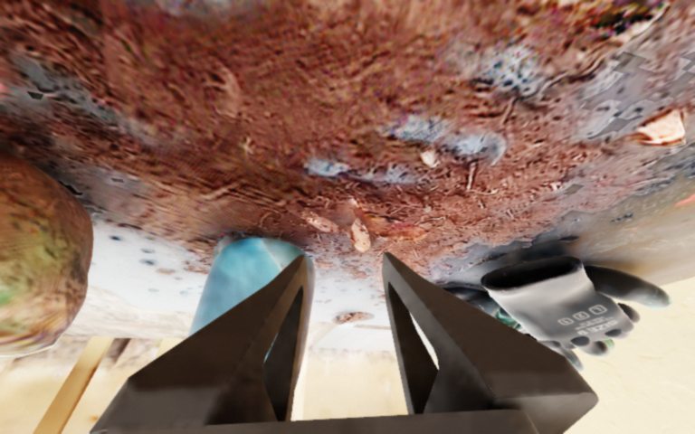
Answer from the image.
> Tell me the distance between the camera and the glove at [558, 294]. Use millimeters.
~207 mm
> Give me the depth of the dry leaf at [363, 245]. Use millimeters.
~189 mm
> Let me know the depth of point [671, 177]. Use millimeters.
~138 mm
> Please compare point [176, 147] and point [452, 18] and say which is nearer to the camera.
point [452, 18]
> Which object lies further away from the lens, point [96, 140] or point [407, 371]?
point [96, 140]
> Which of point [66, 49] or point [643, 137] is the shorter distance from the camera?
point [66, 49]
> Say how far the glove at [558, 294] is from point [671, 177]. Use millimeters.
~117 mm
